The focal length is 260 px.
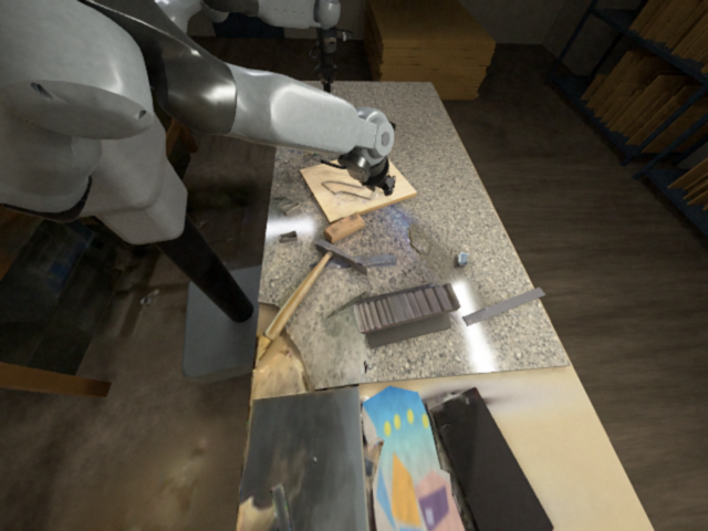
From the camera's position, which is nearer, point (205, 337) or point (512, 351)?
point (512, 351)

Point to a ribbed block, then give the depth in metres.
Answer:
[414,306], 0.608 metres

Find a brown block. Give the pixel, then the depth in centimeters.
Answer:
(350, 221), 79.4 centimeters

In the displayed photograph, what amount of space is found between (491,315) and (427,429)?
1.066 ft

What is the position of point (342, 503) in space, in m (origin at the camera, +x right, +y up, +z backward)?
(-0.021, -0.435, -0.475)

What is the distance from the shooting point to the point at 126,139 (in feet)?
1.682

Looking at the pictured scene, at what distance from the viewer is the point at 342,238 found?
800 millimetres

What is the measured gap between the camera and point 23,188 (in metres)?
0.331

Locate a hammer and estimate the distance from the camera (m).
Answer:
(280, 316), 0.632 m

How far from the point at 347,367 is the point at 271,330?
200 millimetres

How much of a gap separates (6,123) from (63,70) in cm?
12.0

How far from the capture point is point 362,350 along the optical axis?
626 millimetres

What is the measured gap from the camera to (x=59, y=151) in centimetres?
26.4

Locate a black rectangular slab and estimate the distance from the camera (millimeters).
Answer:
(505,506), 489 millimeters

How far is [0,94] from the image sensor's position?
0.562ft

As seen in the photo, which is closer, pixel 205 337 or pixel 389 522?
pixel 389 522

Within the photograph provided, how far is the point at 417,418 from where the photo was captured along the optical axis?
569 mm

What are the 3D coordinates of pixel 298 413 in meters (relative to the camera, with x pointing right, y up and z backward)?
(-0.117, -0.310, -0.545)

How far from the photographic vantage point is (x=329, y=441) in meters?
0.523

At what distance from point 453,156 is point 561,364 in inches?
31.40

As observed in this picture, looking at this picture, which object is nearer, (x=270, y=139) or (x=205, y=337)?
(x=270, y=139)

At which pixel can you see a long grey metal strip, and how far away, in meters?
(467,319), 0.675 meters
